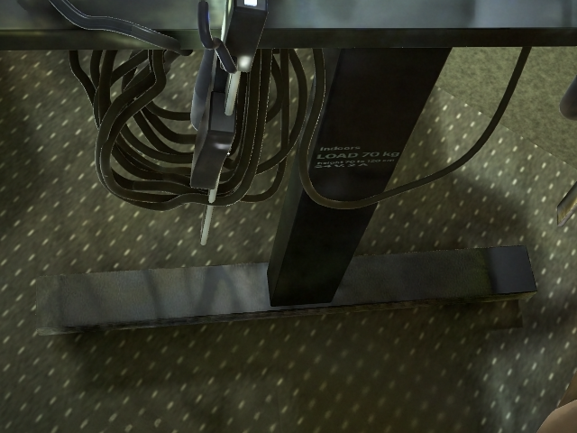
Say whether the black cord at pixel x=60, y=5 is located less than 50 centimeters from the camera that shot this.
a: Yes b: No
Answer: a
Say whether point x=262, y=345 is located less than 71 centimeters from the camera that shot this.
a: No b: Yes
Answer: a
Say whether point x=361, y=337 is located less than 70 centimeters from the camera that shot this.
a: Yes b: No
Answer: b
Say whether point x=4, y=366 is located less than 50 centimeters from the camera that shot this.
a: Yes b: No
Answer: b
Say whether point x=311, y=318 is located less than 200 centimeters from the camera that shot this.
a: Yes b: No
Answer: a
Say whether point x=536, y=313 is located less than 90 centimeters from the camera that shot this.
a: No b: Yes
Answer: a
